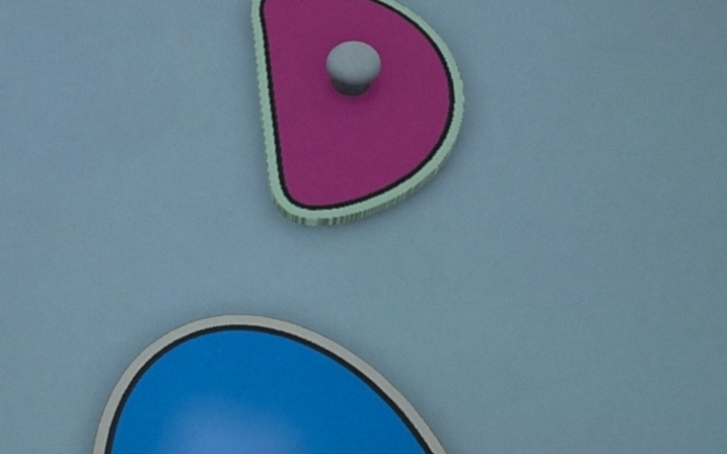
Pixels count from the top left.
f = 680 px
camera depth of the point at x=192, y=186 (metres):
0.16
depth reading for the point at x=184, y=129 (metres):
0.17
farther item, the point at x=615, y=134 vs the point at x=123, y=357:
point at x=615, y=134
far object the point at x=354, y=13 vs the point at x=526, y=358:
point at x=354, y=13
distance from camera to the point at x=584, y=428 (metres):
0.14
